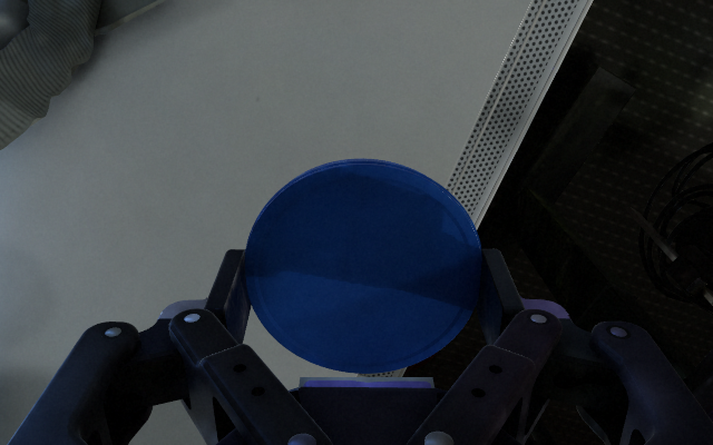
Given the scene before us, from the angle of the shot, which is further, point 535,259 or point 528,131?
point 528,131

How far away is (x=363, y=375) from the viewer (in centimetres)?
65.8

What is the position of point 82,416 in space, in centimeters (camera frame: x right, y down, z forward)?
(-5.7, 4.1, 12.1)

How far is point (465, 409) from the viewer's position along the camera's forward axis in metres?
0.116

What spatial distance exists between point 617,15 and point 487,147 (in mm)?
731

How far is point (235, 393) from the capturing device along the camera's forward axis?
0.119 m

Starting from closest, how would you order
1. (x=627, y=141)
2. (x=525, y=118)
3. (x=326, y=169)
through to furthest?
(x=326, y=169) → (x=525, y=118) → (x=627, y=141)

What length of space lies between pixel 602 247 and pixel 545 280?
454 mm

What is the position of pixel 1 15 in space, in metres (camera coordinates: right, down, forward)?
(-0.189, -0.111, 0.309)

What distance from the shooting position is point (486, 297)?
182 mm

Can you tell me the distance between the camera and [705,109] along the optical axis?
118.5cm

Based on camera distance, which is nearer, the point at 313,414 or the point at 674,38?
the point at 313,414

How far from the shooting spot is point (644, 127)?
1194 mm

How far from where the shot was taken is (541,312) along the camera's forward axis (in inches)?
6.04

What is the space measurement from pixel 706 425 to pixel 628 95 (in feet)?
3.531

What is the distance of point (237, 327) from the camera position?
174 mm

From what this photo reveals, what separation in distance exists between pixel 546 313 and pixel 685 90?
1.218 meters

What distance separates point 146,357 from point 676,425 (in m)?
0.121

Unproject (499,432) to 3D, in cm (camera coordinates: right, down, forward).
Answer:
(3.0, 4.3, 12.0)

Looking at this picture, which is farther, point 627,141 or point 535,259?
point 627,141

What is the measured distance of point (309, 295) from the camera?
0.193 m

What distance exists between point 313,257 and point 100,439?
0.268ft

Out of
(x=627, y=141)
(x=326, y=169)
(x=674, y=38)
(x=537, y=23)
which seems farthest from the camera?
(x=627, y=141)
